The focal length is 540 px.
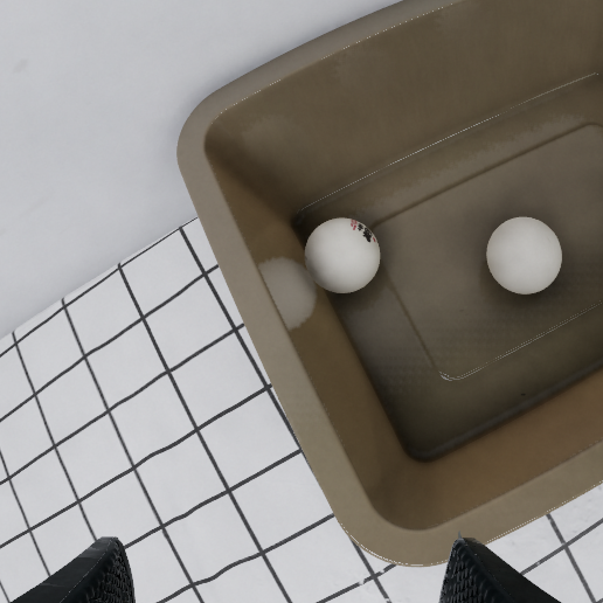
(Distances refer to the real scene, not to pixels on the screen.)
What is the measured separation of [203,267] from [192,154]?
0.315ft

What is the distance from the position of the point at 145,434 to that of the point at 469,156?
25.3cm

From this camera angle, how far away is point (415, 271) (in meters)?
0.290

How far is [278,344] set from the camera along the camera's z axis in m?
0.204

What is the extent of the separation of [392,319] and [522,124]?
150 mm

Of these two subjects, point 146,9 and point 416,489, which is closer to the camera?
point 146,9

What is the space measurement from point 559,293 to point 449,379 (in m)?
0.078

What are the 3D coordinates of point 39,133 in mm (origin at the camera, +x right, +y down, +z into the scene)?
(-120, -80, 220)

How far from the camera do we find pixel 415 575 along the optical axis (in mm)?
248

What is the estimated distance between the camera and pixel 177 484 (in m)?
0.288

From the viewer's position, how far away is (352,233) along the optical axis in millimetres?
264

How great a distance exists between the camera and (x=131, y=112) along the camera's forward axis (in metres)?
0.239

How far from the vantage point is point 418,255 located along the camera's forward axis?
11.49 inches

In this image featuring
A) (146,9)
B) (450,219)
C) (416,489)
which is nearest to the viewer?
(146,9)

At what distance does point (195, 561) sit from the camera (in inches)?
10.75

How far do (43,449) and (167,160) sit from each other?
0.653 ft

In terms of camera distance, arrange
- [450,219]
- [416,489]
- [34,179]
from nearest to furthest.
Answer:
[416,489] → [34,179] → [450,219]

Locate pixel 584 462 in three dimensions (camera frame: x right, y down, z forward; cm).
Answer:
(10.2, 5.5, 16.7)

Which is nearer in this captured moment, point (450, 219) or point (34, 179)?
point (34, 179)

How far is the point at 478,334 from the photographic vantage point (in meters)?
0.273

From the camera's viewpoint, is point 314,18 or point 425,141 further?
point 425,141

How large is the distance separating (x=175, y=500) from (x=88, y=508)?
0.205 ft

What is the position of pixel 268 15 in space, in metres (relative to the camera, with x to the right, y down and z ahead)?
(-0.014, -0.131, 0.222)
